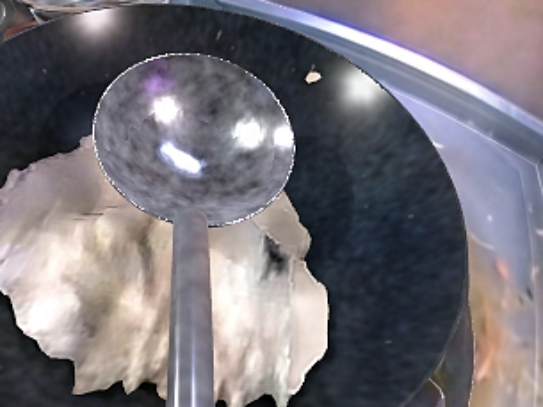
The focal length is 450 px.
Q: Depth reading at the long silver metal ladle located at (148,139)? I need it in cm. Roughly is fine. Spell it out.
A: twenty-nine centimetres
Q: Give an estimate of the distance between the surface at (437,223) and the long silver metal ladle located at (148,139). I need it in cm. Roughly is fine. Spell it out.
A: twenty centimetres
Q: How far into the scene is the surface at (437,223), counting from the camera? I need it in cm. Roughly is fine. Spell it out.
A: thirty centimetres
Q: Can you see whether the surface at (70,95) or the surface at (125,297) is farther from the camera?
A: the surface at (70,95)
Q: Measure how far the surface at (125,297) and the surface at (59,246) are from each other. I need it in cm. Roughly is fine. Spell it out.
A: five centimetres
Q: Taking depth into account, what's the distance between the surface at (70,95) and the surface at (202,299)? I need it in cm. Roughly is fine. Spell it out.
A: twenty-three centimetres
